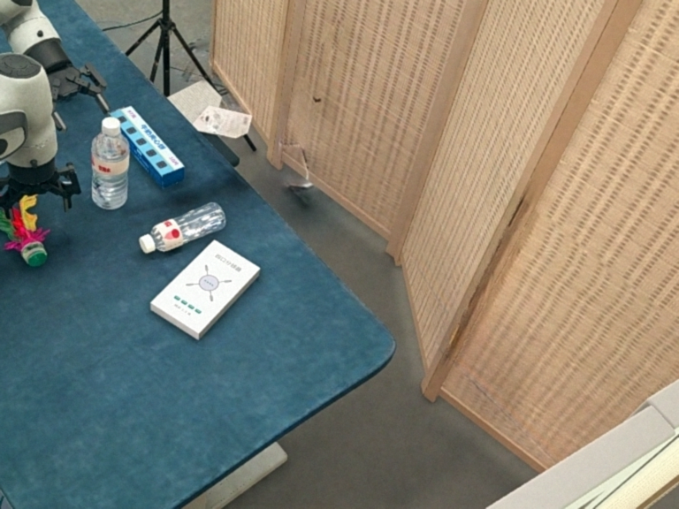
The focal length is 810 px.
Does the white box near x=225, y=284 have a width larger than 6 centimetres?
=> Yes.
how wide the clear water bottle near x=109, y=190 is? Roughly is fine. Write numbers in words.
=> Six centimetres.
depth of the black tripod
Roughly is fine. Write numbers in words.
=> Two hundred sixty-one centimetres.
